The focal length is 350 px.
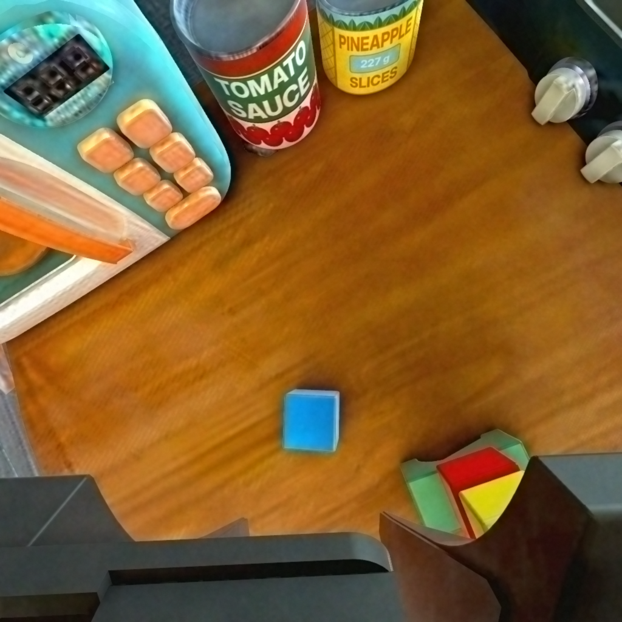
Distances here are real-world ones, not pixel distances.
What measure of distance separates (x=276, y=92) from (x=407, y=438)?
0.216m

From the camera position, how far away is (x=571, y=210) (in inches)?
8.41

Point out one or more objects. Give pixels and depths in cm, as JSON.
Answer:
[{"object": "stove knob", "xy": [560, 87], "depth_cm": 19.4}, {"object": "tomato sauce can", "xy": [274, 103], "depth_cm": 20.2}, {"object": "blue cube", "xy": [317, 434], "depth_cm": 18.7}]

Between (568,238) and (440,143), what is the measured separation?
0.100m

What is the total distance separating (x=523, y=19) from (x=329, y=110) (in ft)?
0.416

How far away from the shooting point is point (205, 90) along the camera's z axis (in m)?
0.259

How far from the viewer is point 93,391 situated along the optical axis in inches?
9.42

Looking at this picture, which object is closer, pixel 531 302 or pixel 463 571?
pixel 463 571

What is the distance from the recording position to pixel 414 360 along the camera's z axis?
0.703 ft

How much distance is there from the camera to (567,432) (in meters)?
0.198

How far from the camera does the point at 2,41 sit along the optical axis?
102 mm

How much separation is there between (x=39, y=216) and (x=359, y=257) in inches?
6.71

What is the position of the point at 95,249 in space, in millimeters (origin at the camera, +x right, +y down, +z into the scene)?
(-119, -34, 191)

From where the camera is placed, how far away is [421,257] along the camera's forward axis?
22.2 cm

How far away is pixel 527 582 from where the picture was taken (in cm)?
5.2

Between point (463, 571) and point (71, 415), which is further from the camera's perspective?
point (71, 415)

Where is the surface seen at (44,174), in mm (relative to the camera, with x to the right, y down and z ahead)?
(-115, -59, 150)
